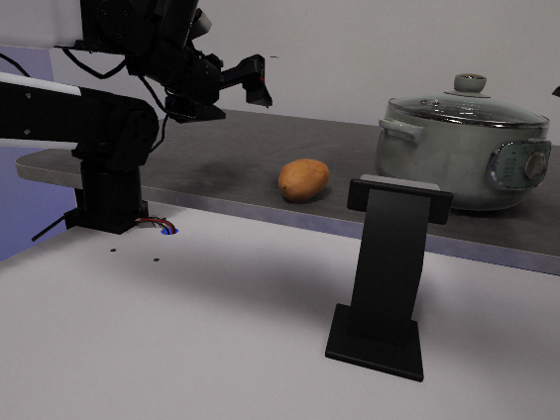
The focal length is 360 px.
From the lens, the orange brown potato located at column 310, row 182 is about 20.5 in away.
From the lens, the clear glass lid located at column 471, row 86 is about 21.2 in away.
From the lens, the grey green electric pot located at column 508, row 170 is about 18.7 in away.
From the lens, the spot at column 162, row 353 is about 9.8 in away.
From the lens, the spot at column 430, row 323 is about 11.7 in away.
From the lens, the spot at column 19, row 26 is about 11.1 in away.
